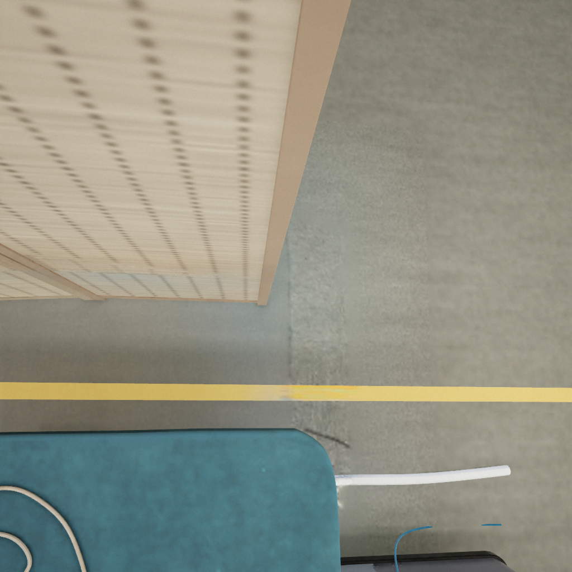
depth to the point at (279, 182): 42.7 centimetres.
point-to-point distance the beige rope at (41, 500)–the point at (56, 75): 47.4 centimetres.
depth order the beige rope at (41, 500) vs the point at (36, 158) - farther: The beige rope at (41, 500).
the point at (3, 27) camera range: 23.6 centimetres.
